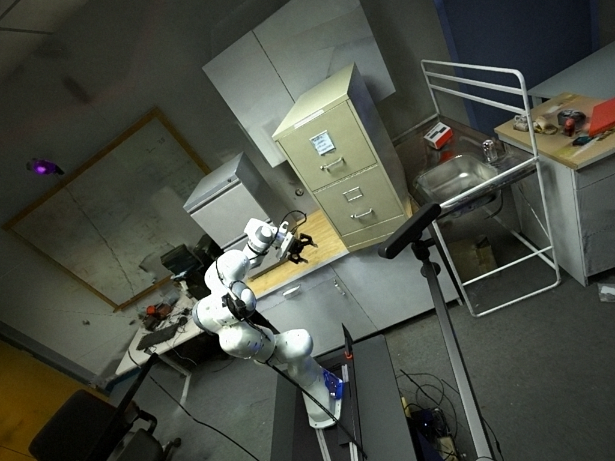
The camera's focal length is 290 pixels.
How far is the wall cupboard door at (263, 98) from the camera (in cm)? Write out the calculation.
Real size ≈ 37.9 cm
Opposite edges: (236, 117), (284, 84)
Size in the image = √((284 − 236)² + (117 − 84)²) = 58 px
Depth = focal length × real size ÷ size in the image = 290 × 37.9 ÷ 58 = 189.5 cm
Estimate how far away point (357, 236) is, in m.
1.614
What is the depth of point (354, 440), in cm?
106.1
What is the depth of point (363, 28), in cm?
175.7
